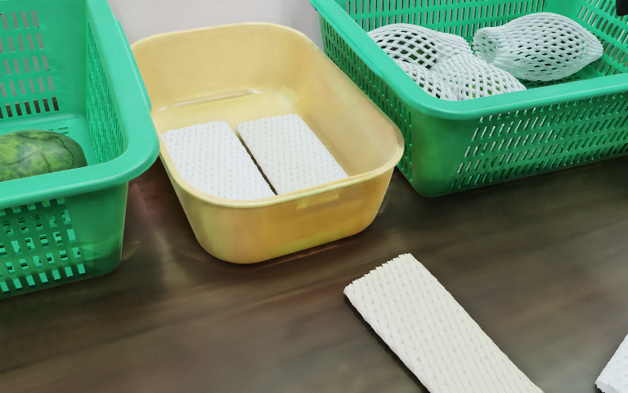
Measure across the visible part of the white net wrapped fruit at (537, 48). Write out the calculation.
True size: about 7.1 cm
Edge pixels: (528, 14), (547, 81)
Size in the image = sqrt((547 - 528)^2 + (81 - 14)^2) = 70 px
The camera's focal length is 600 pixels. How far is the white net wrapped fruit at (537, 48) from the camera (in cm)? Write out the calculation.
Depth = focal length * true size / size in the image = 600 * 7.1 / 70 = 60.9 cm
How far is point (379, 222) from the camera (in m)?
0.450
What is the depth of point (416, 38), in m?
0.560
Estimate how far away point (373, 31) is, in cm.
57.0
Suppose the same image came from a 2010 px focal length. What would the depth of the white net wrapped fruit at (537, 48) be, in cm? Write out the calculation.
Depth = focal length * true size / size in the image = 2010 * 7.1 / 70 = 203.9 cm
